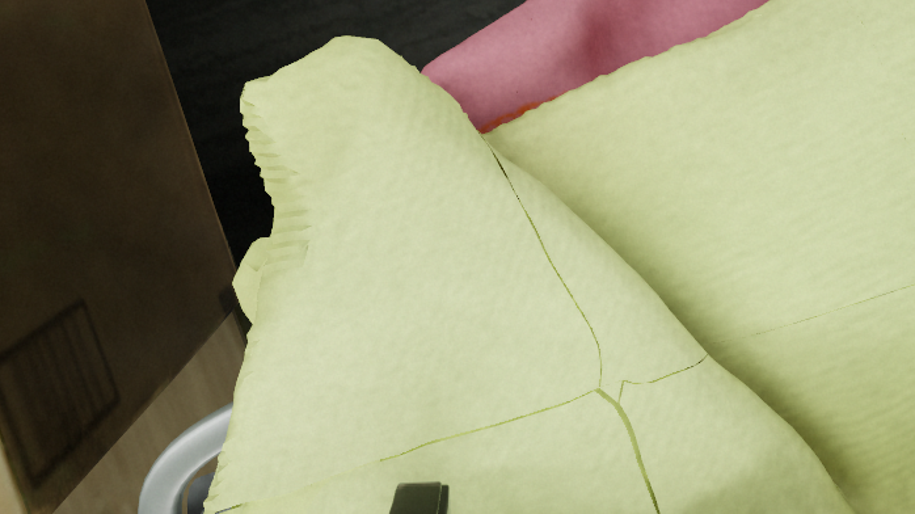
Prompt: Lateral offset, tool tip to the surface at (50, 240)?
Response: Left by 184 mm.

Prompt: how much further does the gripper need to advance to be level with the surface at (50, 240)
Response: 208 mm.

